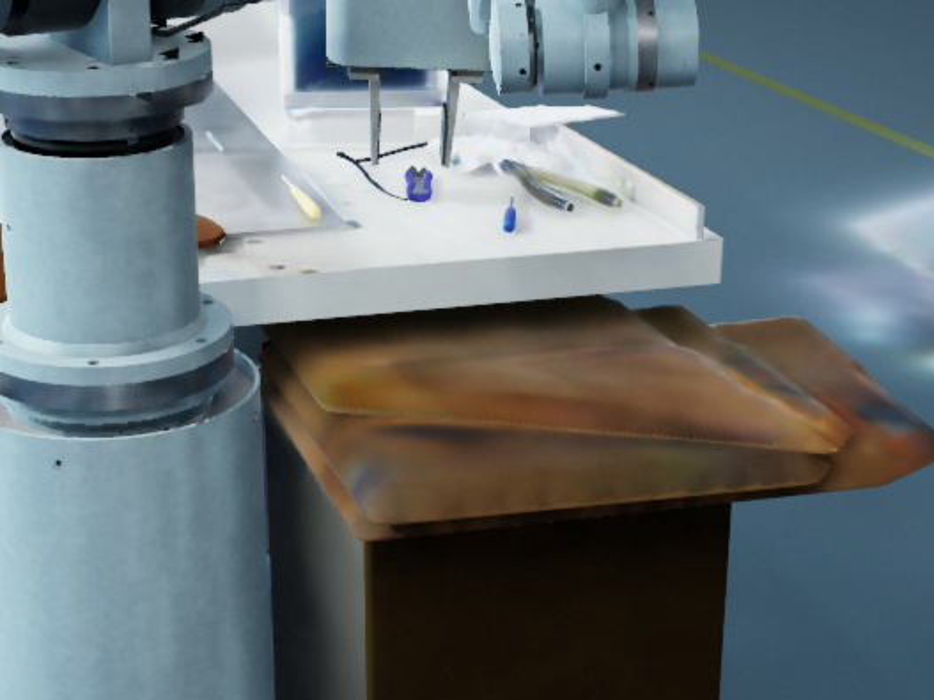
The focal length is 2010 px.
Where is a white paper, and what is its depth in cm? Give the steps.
Pixel: (513, 117)
Endpoints: (462, 128), (623, 113)
Size in pixels = sqrt((623 - 462)^2 + (128 - 113)^2) = 162 px
True size: about 16.4 cm
Depth = focal length * true size / size in pixels = 2010 * 16.4 / 162 = 203.5 cm
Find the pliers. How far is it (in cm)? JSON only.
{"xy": [536, 179], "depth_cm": 186.8}
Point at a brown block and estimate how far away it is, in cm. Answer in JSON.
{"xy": [365, 458], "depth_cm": 153.4}
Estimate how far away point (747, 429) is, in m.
1.579
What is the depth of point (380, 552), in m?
1.582
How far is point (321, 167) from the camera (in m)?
1.932
